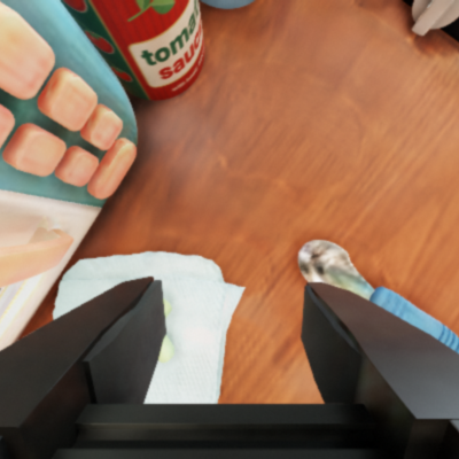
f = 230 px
> how far forward along the gripper's axis is the spot at pixel <360, 16> relative to the finger tips
Reply in plain English.
About 5 inches, forward only.
> how far forward along the gripper's axis is the spot at pixel <248, 170> relative to the finger tips
Reply in plain English.
About 4 inches, forward only.
> Gripper aimed at the spot at pixel <248, 170>, within 0.7 inches?
No
